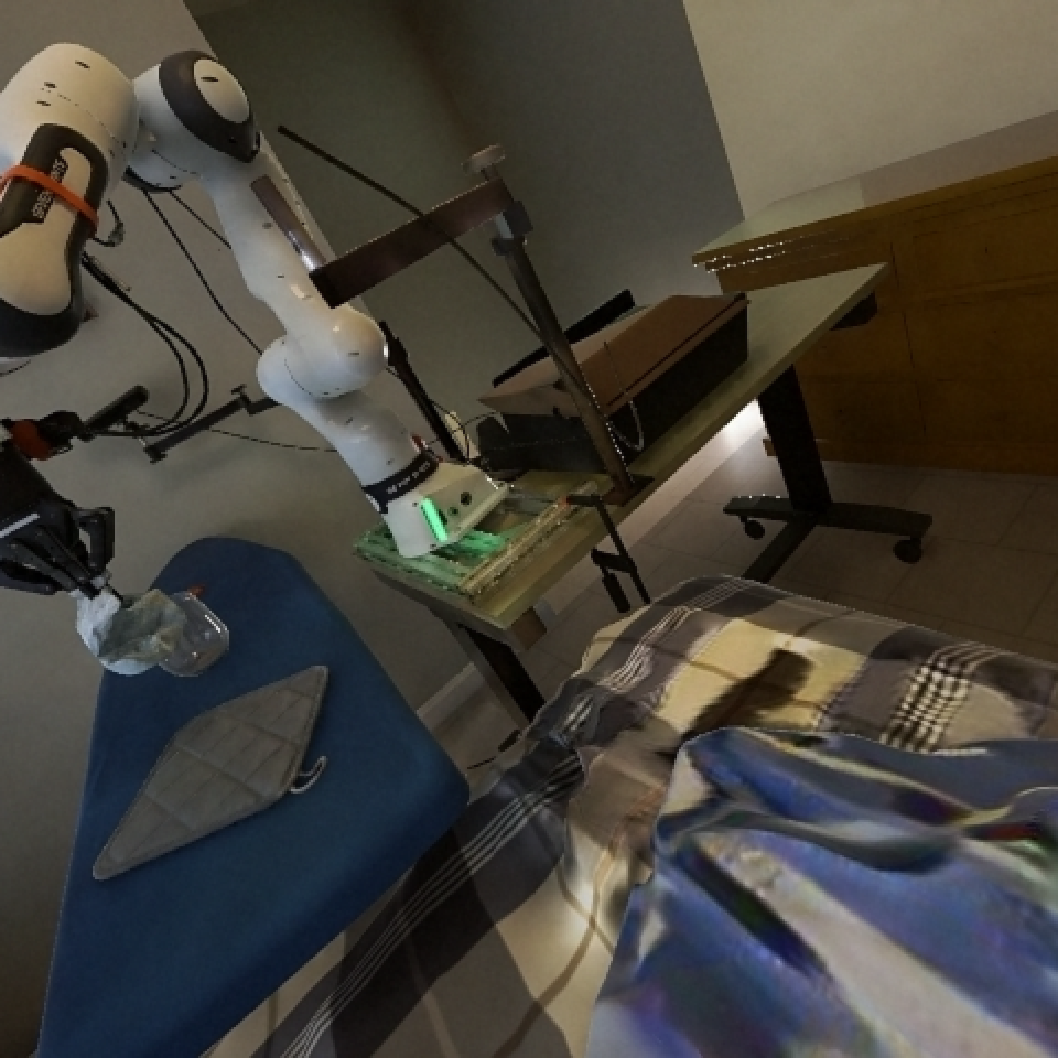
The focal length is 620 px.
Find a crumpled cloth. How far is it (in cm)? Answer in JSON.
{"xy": [122, 633], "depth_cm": 65.1}
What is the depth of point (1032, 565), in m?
1.562
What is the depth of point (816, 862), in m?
0.430
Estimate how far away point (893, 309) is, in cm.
182.9
